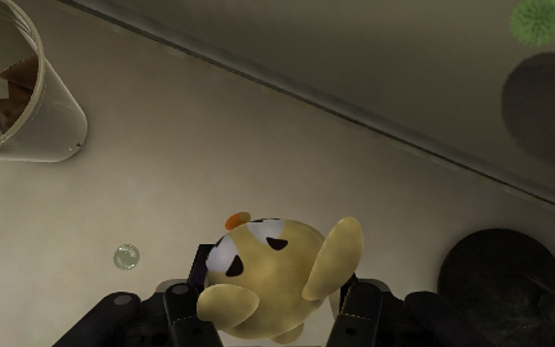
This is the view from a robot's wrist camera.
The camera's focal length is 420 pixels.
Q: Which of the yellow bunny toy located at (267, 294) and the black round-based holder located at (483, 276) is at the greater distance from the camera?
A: the black round-based holder
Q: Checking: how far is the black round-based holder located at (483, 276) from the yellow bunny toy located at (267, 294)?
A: 0.203 m
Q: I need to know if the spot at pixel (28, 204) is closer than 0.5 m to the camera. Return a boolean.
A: true
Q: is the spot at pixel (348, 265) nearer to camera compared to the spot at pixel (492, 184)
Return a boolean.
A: true
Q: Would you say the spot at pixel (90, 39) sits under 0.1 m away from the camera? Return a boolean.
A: false
